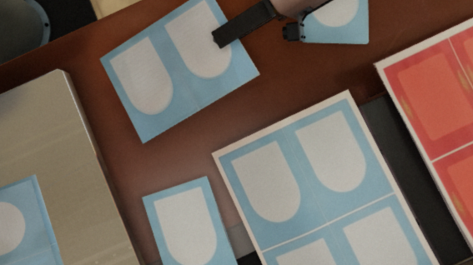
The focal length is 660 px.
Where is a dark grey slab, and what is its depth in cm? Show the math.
Pixel: (398, 163)
Endpoints: (400, 190), (430, 175)
Apparent span = √((430 - 400)² + (190 - 175)²) = 34 px
Real span ≈ 4.6 cm
Depth = focal length × real span / apparent span = 660 × 4.6 / 34 = 89.3 cm
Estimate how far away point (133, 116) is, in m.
0.94
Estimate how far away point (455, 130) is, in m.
0.89
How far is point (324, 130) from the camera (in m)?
0.91
